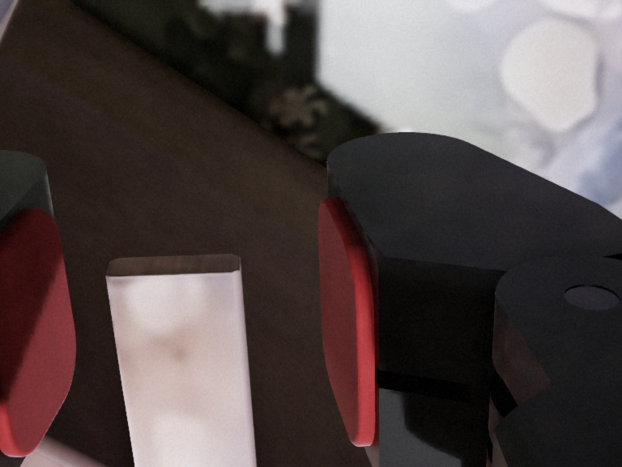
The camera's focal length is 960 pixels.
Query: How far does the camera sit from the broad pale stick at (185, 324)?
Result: 174 mm
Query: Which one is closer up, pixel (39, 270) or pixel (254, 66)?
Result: pixel (39, 270)
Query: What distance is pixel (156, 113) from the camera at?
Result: 366 mm
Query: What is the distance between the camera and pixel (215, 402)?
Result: 182 mm
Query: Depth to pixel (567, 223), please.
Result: 131 mm
